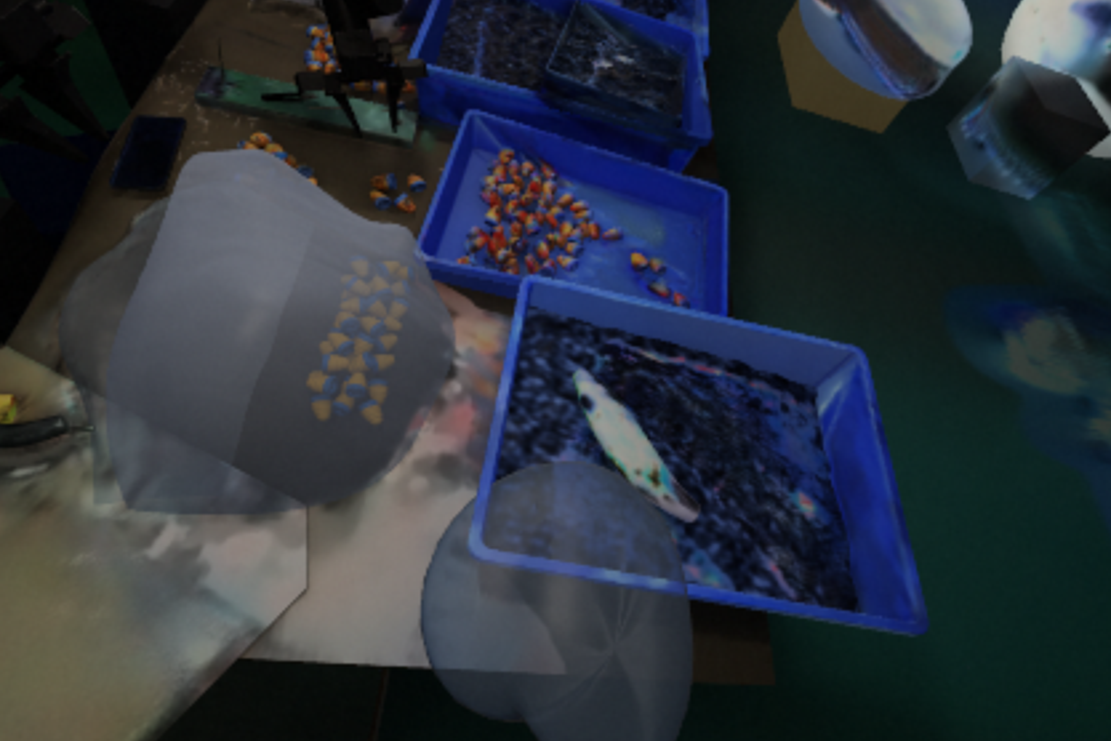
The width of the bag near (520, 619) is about 11.9 inches.
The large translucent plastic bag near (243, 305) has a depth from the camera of 24.2 inches.
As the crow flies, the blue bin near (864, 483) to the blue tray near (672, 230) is 22.0 inches.
